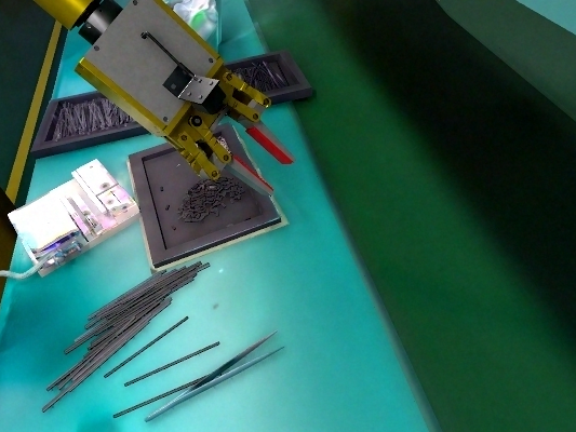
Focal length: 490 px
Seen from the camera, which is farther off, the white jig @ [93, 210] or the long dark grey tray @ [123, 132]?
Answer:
the long dark grey tray
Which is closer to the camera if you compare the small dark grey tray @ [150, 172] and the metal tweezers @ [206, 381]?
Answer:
the metal tweezers
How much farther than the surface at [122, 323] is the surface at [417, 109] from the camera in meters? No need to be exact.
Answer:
0.22 m
